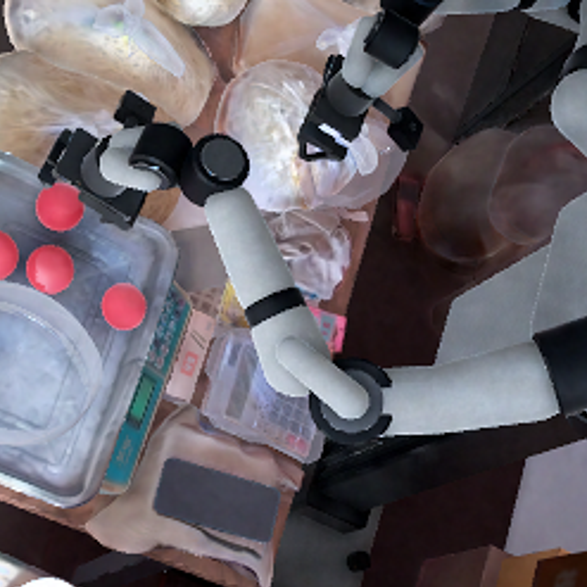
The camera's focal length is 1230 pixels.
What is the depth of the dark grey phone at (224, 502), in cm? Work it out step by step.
Real size ~ 15.6 cm
Edge pixels: (159, 483), (275, 517)
Apparent size = sqrt((275 - 159)**2 + (517 - 483)**2) = 121 px
Distance = focal length * real size / apparent size = 1230 * 15.6 / 121 = 158.6 cm
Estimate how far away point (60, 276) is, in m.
1.47
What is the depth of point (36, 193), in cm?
154.0
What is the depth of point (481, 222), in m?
2.62
